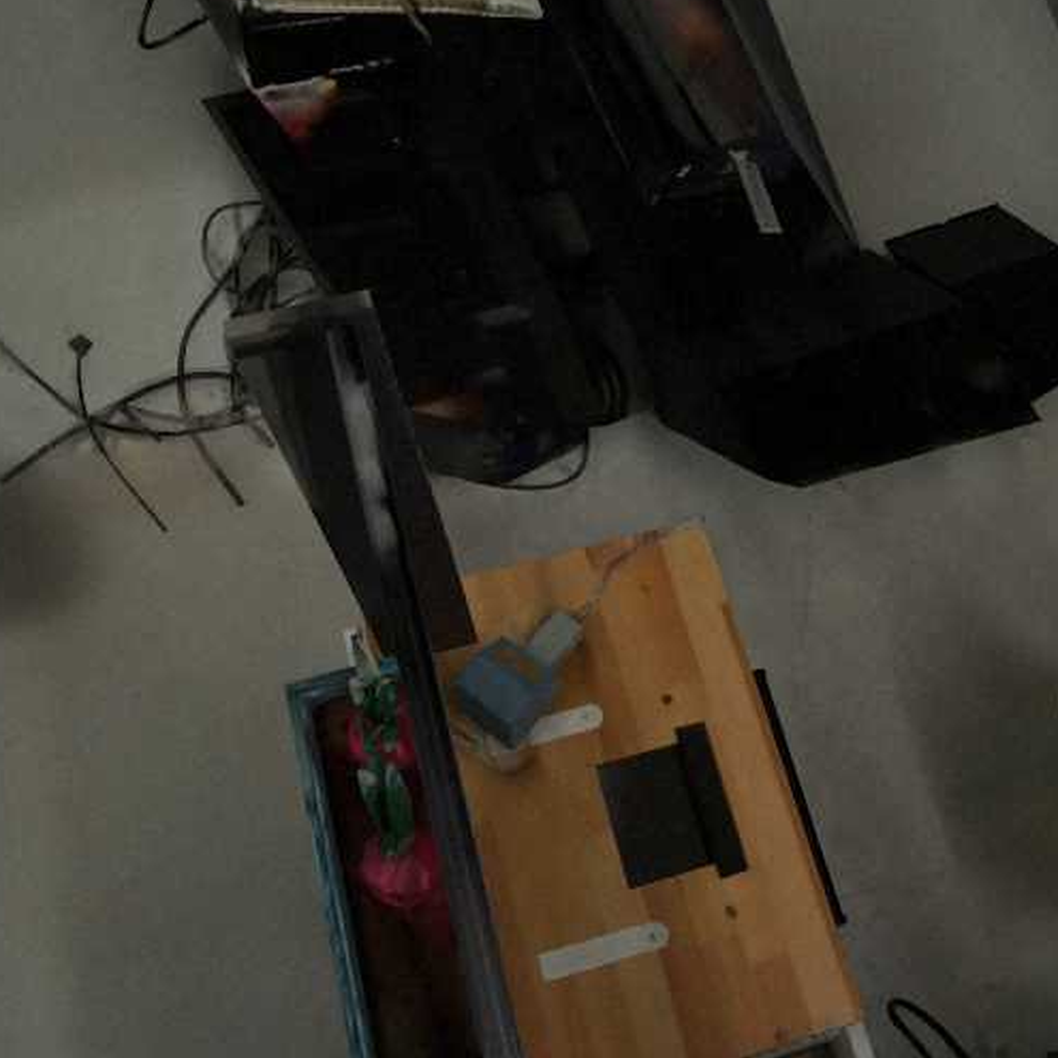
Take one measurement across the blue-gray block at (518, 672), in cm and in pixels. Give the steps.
Real span ≈ 10.7 cm
Endpoints: (477, 724), (566, 613)
Apparent span = √((566 - 477)² + (724 - 613)²) = 142 px
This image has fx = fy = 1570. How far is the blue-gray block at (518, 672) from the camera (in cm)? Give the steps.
Distance from the camera = focal length × real span / apparent span = 1570 × 10.7 / 142 = 118.3 cm
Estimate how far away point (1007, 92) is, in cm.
224.5
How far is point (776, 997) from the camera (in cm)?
110.2
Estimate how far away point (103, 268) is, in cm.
206.3
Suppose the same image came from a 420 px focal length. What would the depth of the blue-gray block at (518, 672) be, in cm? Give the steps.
Distance from the camera = focal length × real span / apparent span = 420 × 10.7 / 142 = 31.6 cm
